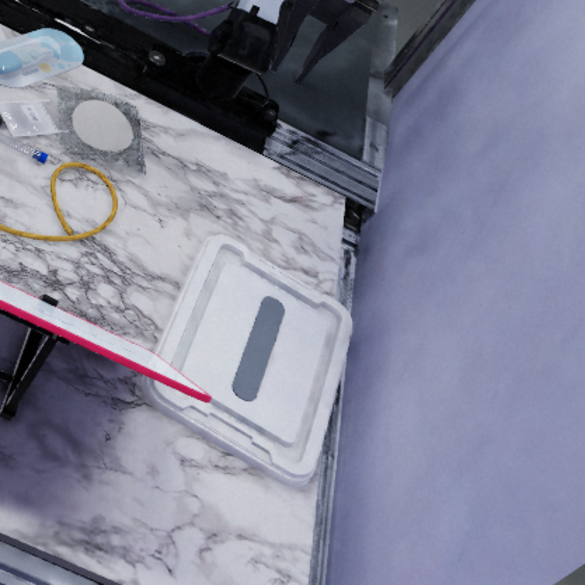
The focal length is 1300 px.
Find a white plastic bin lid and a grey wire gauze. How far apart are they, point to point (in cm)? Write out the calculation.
White plastic bin lid: at (275, 341), depth ≈ 152.7 cm
Grey wire gauze: at (105, 119), depth ≈ 165.9 cm
Offset across the image ≈ 33.7 cm
Depth offset = 165.9 - 152.7 = 13.2 cm
Straight-line distance = √(offset across the image² + depth offset²) = √(33.7² + 13.2²) = 36.2 cm
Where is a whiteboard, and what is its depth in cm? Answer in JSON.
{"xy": [2, 300], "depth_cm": 109.3}
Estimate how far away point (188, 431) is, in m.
1.404
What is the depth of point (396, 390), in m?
1.471
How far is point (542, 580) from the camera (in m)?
1.086
